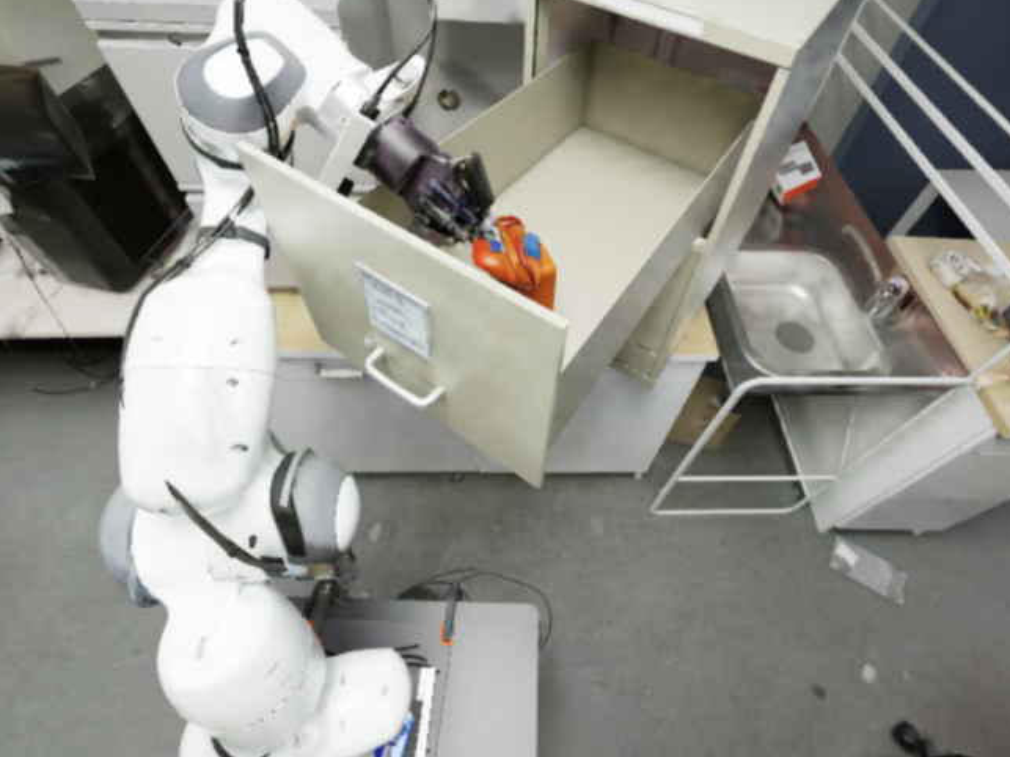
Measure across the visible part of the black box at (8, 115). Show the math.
True size ≈ 23.8 cm
Edges: (2, 169), (14, 66)
Size in pixels = √((14 − 2)² + (169 − 66)²) = 104 px
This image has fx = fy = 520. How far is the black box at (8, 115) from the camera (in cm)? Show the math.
Depth = focal length × true size ÷ size in pixels = 520 × 23.8 ÷ 104 = 119.0 cm
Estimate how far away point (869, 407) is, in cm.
167.1
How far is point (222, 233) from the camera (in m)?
0.53
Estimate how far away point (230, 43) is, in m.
0.47
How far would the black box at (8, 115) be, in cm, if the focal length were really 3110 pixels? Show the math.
Depth = focal length × true size ÷ size in pixels = 3110 × 23.8 ÷ 104 = 711.7 cm
